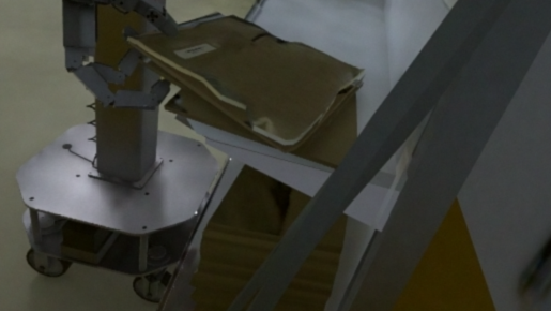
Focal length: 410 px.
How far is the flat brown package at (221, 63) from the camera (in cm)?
56.3
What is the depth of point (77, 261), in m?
1.220
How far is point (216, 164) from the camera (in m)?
1.484
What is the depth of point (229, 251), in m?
0.591
